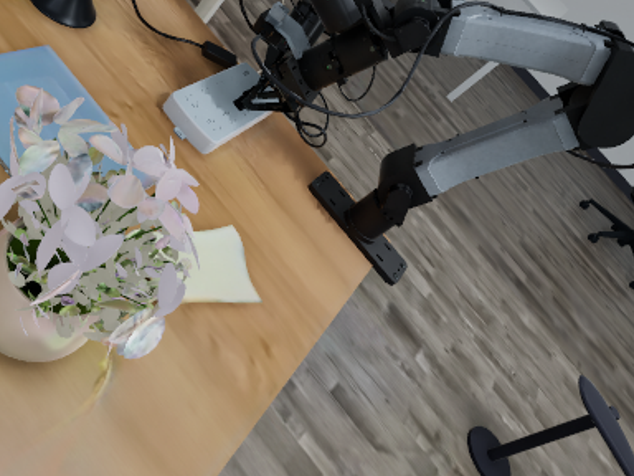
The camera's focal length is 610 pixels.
Input: What's the distance to the stool at x=477, y=440 from the camera position?
a: 2.265 m
b: 1.165 m
Output: a
Input: Find the distance between the white power strip at x=205, y=109 and the camera.
a: 0.532 m
b: 0.814 m
Output: b
Input: Is the spot at x=400, y=156 nearer to the camera than the spot at x=197, y=435, or the other way round?
a: the spot at x=197, y=435
b: the spot at x=400, y=156
Output: a
Input: Measure how far the stool at x=477, y=440 and the white power strip at x=205, y=109 are from each other.
a: 1.824 m
b: 1.047 m
Output: a
Input: I want to know how far the spot at x=147, y=171 is from the spot at x=197, y=435.
a: 0.140 m
b: 0.271 m
Output: b
Input: Could you check which is nearer to the camera, the spot at x=147, y=171 or the spot at x=387, y=290?
a: the spot at x=147, y=171
b: the spot at x=387, y=290
Output: a
